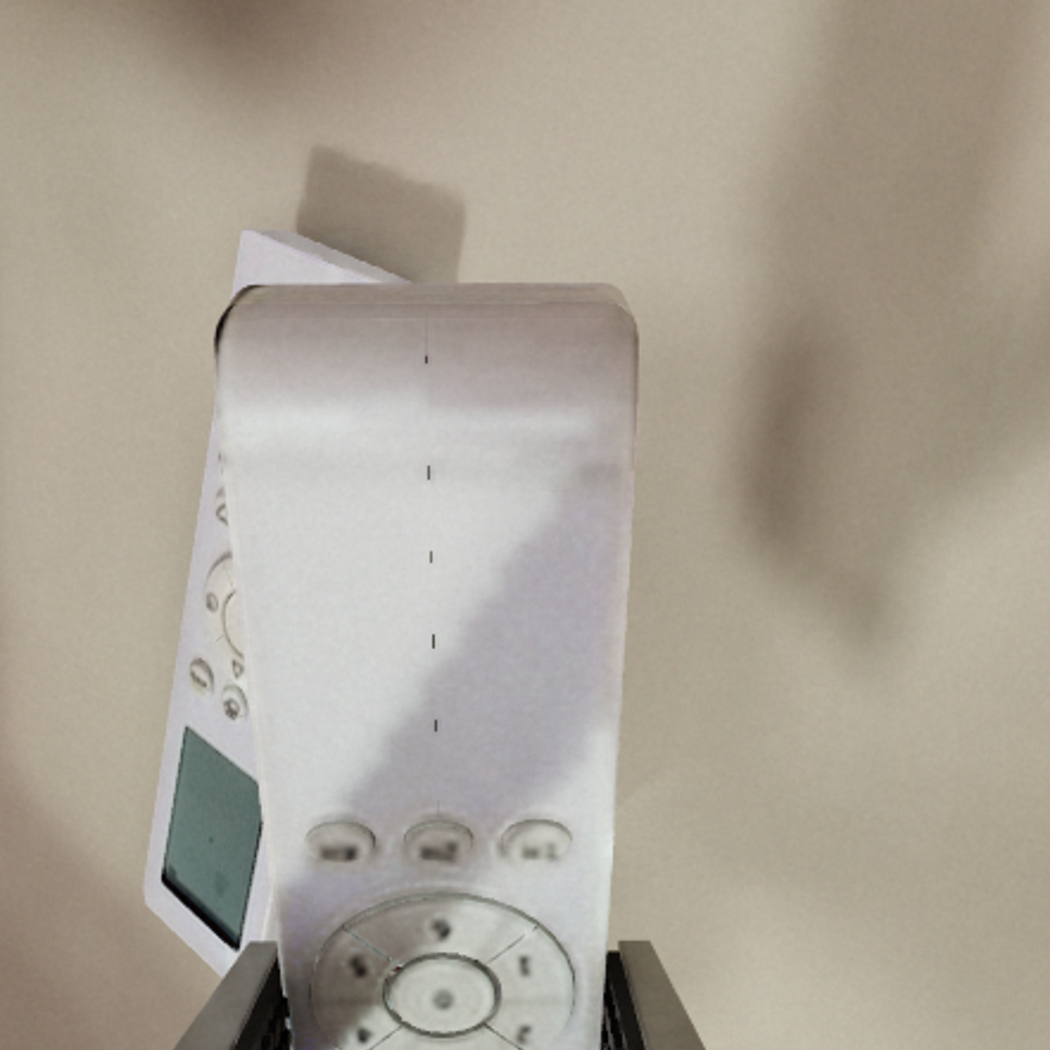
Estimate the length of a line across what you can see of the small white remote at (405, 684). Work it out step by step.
Actual size ~ 4.0 cm
Endpoints: (247, 684), (621, 684)
Apparent size = 621 - 247 = 374 px
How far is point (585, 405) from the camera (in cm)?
11.4
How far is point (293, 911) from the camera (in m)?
0.143
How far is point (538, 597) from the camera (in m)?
0.123
